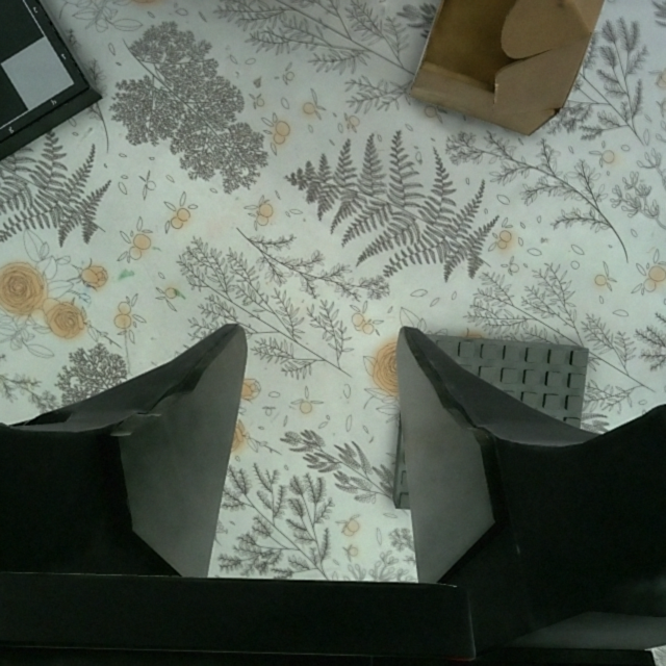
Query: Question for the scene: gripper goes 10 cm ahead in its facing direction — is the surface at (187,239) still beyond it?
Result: yes
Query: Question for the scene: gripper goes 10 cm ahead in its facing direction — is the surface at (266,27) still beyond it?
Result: yes
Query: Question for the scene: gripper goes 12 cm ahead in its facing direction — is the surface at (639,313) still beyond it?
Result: yes
